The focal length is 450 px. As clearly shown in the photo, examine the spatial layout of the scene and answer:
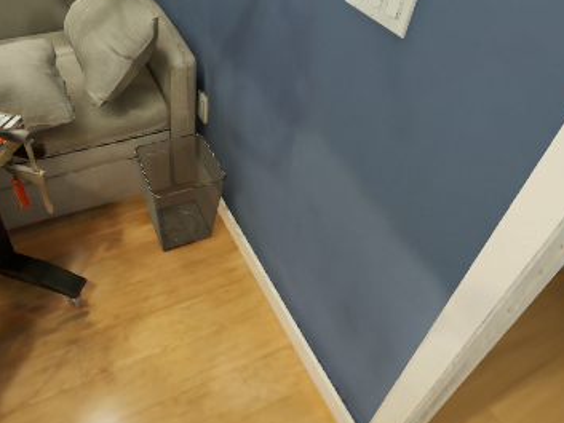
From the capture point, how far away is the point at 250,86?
1322 millimetres

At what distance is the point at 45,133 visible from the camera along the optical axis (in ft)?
4.733

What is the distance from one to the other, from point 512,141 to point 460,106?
0.092 m

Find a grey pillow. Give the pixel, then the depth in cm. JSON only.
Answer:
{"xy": [123, 21], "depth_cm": 133.0}

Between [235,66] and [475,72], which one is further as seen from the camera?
[235,66]

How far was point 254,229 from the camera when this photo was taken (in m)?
1.651

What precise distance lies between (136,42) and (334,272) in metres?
0.911

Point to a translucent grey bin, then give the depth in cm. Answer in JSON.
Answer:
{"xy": [186, 208], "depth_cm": 157.0}

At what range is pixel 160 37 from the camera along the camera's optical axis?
160.0 centimetres

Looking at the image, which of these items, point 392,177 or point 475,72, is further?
point 392,177

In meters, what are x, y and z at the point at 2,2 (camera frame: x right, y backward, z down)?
(-1.239, -1.716, -0.923)

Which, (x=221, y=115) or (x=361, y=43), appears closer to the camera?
(x=361, y=43)

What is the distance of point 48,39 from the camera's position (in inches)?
72.17

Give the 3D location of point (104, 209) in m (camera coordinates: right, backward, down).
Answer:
(-0.741, -1.812, -0.020)

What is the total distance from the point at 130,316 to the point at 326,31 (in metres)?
1.134

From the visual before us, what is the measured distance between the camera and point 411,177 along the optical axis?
2.875 feet

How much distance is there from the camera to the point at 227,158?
5.492ft

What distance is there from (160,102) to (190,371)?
3.022ft

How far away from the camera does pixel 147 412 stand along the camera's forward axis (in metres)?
1.378
